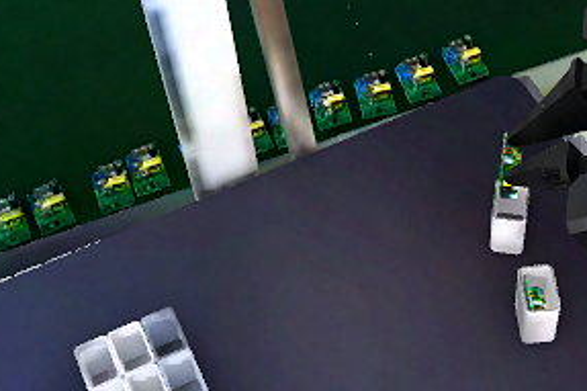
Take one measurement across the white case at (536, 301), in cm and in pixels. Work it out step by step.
Real span: about 5.5 cm
Opposite edges: (533, 266), (541, 341)
Span in pixels = sqrt((541 - 533)^2 + (341 - 266)^2) = 75 px
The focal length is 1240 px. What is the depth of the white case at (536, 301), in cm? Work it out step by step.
Distance from the camera = focal length * real span / span in pixels = 1240 * 5.5 / 75 = 90.9 cm
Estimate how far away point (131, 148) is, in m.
1.117
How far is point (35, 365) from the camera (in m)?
0.912
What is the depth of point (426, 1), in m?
1.200
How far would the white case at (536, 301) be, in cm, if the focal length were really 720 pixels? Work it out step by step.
Distance from the camera = focal length * real span / span in pixels = 720 * 5.5 / 75 = 52.8 cm
